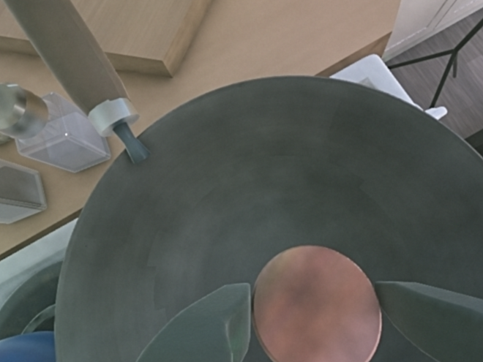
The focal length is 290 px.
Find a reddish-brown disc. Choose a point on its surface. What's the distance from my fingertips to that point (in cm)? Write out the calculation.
Where the fingertips would meet: pixel (314, 290), depth ≈ 14.1 cm
Reddish-brown disc: pixel (335, 316), depth ≈ 13.6 cm
Ahead = object depth - fingertip depth = 13.6 - 14.1 = -0.5 cm
Right of the fingertips ≈ 0.9 cm
Down from the fingertips ≈ 1.0 cm
Straight-line distance = sqrt(ahead^2 + right^2 + down^2) = sqrt((-0.5)^2 + 0.9^2 + 1.0^2) = 1.4 cm
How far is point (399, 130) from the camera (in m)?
0.184
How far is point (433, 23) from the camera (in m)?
1.099
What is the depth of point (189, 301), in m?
0.232
